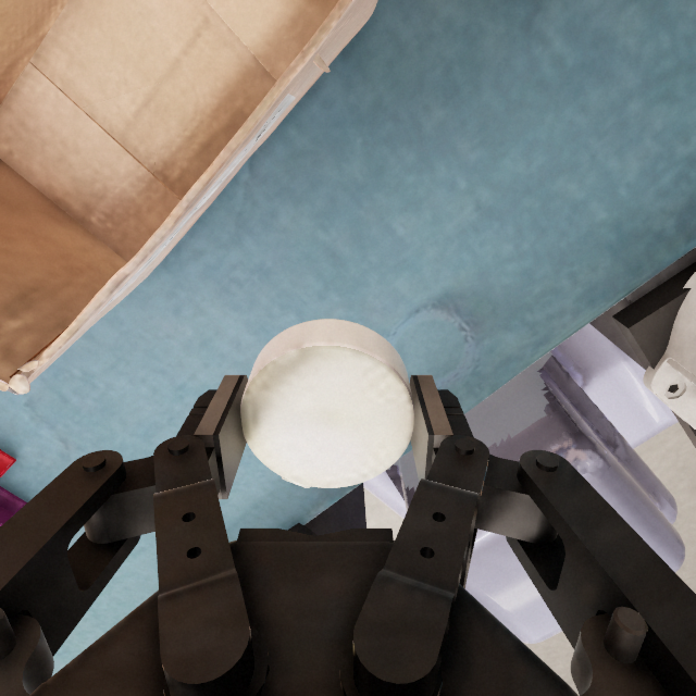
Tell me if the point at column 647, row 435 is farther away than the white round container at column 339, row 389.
Yes

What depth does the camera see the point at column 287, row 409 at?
0.147 m

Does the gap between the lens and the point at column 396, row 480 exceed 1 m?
No

